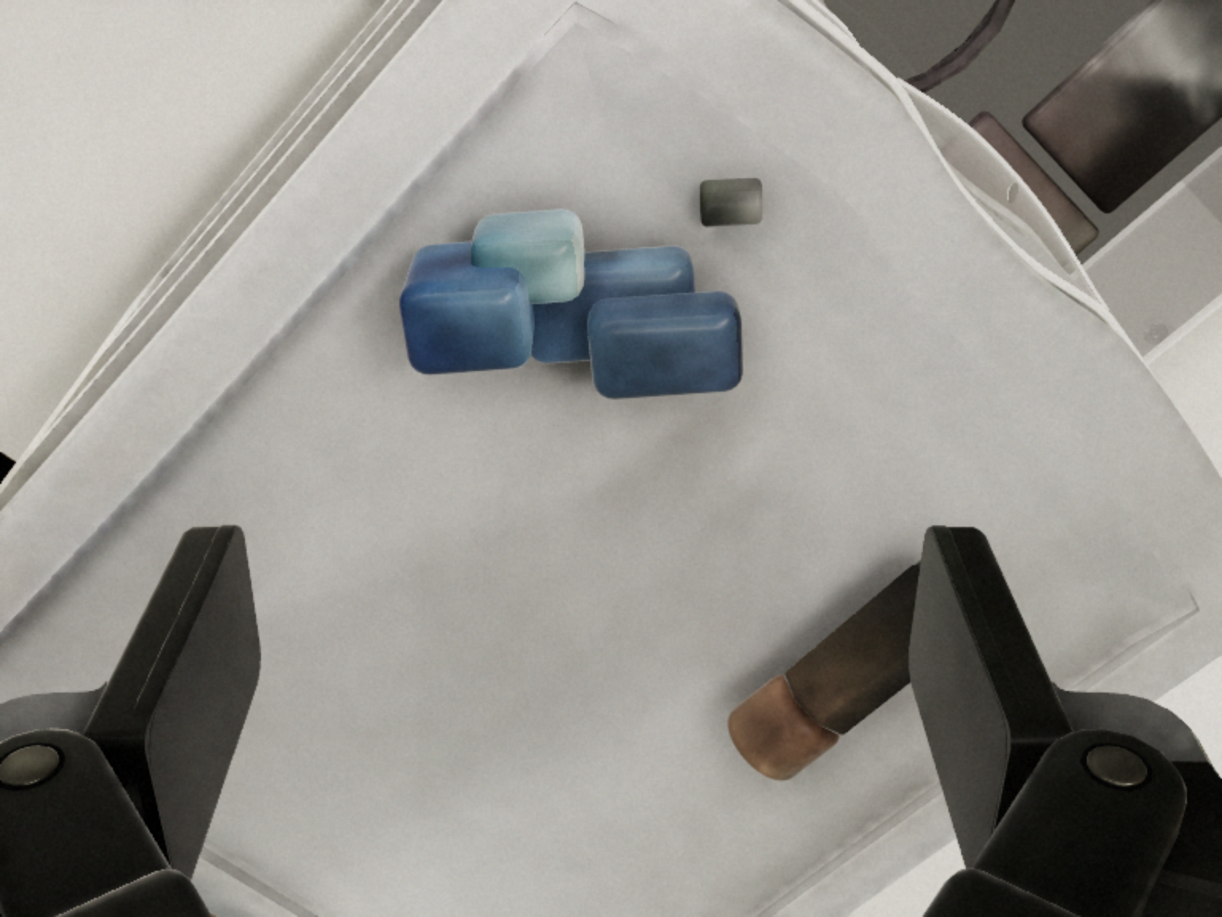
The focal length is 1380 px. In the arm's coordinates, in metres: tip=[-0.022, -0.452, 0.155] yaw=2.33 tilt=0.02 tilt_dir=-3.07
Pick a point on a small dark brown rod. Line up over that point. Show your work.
Small dark brown rod: pixel (793, 721)
Where the gripper would land: (587, 344)
Offset right in the picture ~ 0.036 m
Offset up in the picture ~ -0.063 m
Picture right, in the arm's axes = (cos(yaw), sin(yaw)) = (cos(2.33), sin(2.33)) = (-0.688, 0.725)
Picture up, in the arm's axes = (-sin(yaw), cos(yaw)) = (-0.725, -0.688)
Move = offset right * picture right + offset up * picture up = 0.036 * (-0.688, 0.725) + (-0.063) * (-0.725, -0.688) = (0.021, 0.069) m
Goal = tip + move = (-0.022, -0.452) + (0.021, 0.069) = (-0.001, -0.383) m
Distance to move = sqrt(0.021**2 + 0.069**2) = 0.072 m
Lined up to begin with (within 0.02 m)? 0.072 >= 0.02, so no
